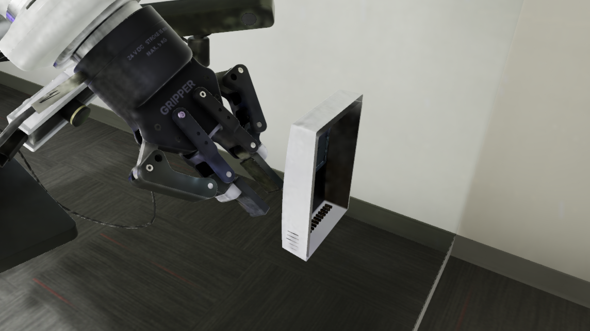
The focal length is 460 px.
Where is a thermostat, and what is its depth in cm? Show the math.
Pixel: (336, 118)
Endpoints: (306, 260), (329, 96)
Size in the image = √((329 − 306)² + (260 − 96)²) = 166 px
Real size ≈ 13.2 cm
Depth = focal length × real size / size in the image = 460 × 13.2 / 166 = 36.6 cm
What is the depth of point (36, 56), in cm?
26.1
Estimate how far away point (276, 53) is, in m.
1.916
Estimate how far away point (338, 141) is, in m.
0.401
